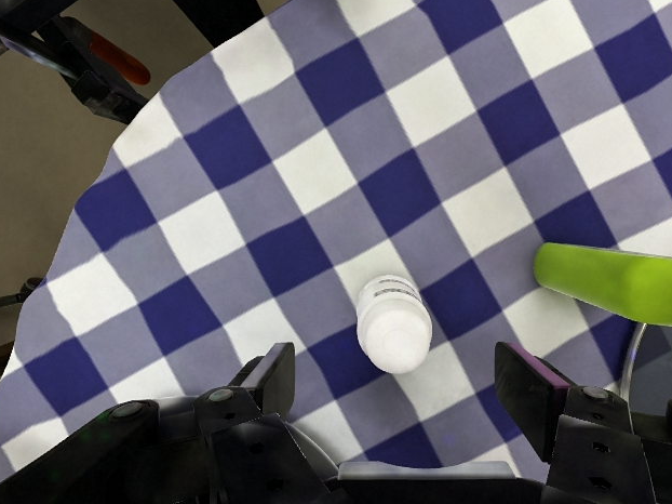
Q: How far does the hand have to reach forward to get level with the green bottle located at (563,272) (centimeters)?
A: 5.5cm.
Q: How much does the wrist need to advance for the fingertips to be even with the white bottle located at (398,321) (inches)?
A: 0.8in.
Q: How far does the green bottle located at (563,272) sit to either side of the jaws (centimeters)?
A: Right by 10.0cm.
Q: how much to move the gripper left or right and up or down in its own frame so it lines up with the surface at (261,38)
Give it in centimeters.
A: Left by 7.8cm / up by 17.3cm.
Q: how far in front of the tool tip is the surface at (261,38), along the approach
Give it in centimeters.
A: 9.2cm.
